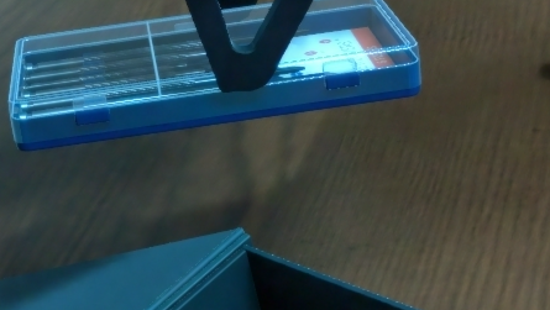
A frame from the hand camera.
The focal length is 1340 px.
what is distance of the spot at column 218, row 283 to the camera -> Its depth is about 419 millimeters.
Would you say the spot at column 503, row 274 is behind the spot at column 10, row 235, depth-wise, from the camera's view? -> No.
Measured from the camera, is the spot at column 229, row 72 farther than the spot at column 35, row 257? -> No.
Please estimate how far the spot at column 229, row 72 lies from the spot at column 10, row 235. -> Around 226 millimeters, point to point.
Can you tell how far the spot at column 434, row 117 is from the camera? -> Looks like 624 millimeters.
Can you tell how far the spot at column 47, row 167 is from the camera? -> Somewhere near 645 millimeters.
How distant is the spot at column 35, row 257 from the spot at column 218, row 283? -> About 187 millimeters, straight-line.
